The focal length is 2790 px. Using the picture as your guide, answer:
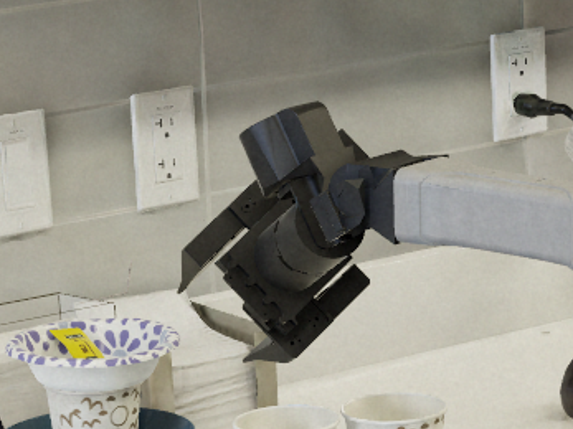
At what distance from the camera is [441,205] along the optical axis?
2.02 metres

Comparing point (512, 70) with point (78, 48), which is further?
point (512, 70)

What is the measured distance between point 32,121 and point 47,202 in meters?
0.08

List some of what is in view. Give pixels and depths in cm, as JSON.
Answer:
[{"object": "purple patterned bowl", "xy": [53, 362], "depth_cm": 234.7}, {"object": "yellow packet", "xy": [78, 340], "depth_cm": 243.5}]

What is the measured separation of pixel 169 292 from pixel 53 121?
0.20 metres

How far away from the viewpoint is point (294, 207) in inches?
83.55

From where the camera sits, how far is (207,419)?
8.439 feet

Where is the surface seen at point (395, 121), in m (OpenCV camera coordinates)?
(0.112, -0.096, 2.861)

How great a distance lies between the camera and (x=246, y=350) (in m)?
2.59

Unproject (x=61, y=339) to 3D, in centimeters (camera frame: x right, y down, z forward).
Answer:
(-19.7, 10.9, 244.2)

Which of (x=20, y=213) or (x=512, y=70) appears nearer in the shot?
(x=20, y=213)

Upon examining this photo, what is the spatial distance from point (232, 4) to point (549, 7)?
401 millimetres

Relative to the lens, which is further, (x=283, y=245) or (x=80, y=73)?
(x=80, y=73)

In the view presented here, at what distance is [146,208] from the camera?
2698mm

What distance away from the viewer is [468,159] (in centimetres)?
292.2

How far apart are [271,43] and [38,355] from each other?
1.737 feet

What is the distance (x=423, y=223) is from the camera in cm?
203.4

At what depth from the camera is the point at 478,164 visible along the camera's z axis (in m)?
2.93
